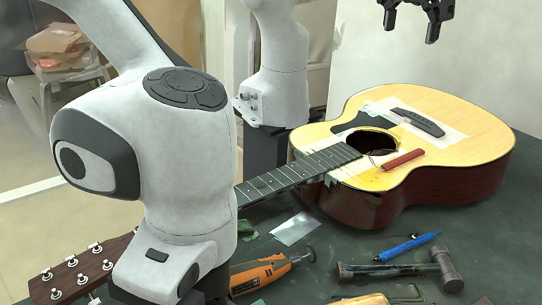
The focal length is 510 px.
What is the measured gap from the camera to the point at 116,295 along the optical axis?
48.1cm

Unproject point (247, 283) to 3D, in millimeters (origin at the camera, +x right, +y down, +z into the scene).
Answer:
(-35, 195, 764)

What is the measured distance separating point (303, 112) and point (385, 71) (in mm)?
531

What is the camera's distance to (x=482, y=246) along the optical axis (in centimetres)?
89.6

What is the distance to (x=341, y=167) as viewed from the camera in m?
0.90

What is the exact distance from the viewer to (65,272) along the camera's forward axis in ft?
2.30

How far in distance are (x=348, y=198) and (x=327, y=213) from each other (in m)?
0.10

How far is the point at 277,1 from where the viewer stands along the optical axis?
1.07 m

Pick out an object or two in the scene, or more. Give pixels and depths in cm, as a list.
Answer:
- acoustic guitar (467, 173): 92.4 cm
- hammer (438, 260): 82.6 cm

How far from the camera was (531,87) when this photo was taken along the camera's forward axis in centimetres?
129.4

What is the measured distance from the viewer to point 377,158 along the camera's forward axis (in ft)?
3.05

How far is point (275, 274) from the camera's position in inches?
31.06

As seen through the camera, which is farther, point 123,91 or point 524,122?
point 524,122

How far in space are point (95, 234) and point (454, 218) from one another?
148.9cm

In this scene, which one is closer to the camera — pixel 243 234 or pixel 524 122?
pixel 243 234

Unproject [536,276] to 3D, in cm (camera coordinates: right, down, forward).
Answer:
(43.2, 20.2, 83.7)

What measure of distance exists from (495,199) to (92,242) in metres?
1.51

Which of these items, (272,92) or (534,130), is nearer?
(272,92)
